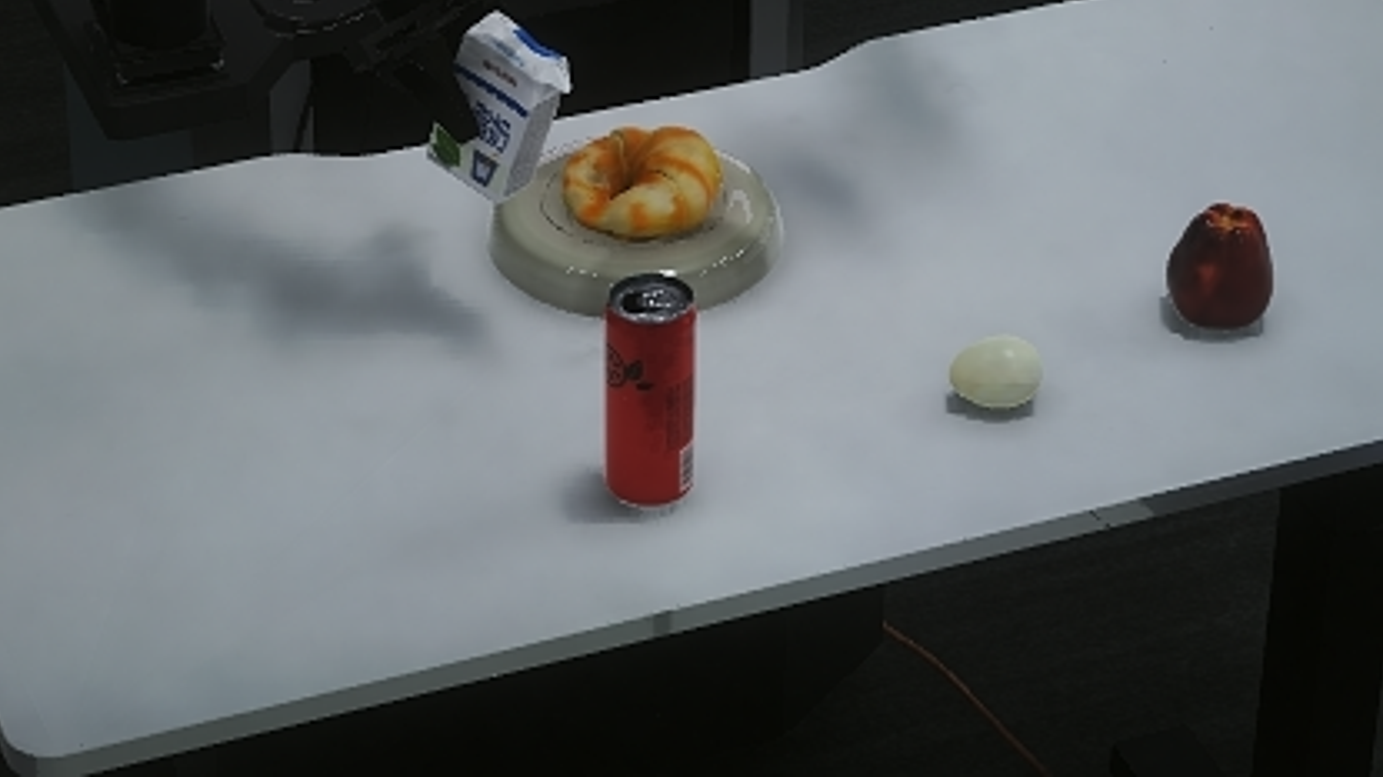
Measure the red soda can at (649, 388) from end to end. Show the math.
Actual size ≈ 15.2 cm
Endpoints: (649, 274), (649, 509)
Size in pixels = 509 − 274 = 235 px
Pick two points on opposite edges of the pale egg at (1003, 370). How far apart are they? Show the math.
Actual size ≈ 6.1 cm
Endpoints: (949, 370), (1042, 370)
Size in pixels = 1042 − 949 = 93 px
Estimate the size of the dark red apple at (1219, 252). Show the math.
Actual size ≈ 8.6 cm
Endpoints: (1219, 203), (1219, 329)
Size in pixels = 329 − 203 = 126 px
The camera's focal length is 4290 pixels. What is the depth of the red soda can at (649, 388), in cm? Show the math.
Distance from the camera = focal length × actual size ÷ size in pixels = 4290 × 15.2 ÷ 235 = 277.5 cm
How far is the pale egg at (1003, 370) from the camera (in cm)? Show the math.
Distance from the camera = focal length × actual size ÷ size in pixels = 4290 × 6.1 ÷ 93 = 281.4 cm
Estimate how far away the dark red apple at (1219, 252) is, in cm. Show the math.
Distance from the camera = focal length × actual size ÷ size in pixels = 4290 × 8.6 ÷ 126 = 292.8 cm
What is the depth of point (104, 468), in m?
2.76
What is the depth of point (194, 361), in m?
2.86
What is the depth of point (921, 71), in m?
3.21
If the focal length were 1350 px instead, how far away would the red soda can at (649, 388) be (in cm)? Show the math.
Distance from the camera = focal length × actual size ÷ size in pixels = 1350 × 15.2 ÷ 235 = 87.3 cm
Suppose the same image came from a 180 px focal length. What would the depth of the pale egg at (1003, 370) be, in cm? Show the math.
Distance from the camera = focal length × actual size ÷ size in pixels = 180 × 6.1 ÷ 93 = 11.8 cm
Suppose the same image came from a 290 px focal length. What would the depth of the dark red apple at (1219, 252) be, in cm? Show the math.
Distance from the camera = focal length × actual size ÷ size in pixels = 290 × 8.6 ÷ 126 = 19.8 cm
